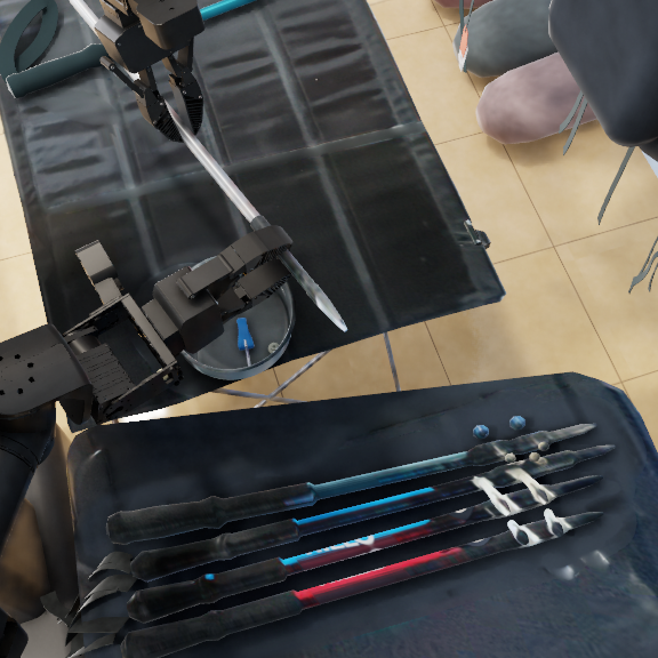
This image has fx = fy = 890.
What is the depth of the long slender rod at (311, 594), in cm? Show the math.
Actual size ≈ 58.0 cm
Edge pixels: (121, 651), (597, 511)
Size in the image = √((597 − 121)² + (651 − 511)²) = 496 px
Depth = focal length × actual size / size in the image = 890 × 58.0 / 496 = 104.1 cm
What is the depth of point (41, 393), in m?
0.788
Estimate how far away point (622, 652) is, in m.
1.029
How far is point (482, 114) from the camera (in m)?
1.817
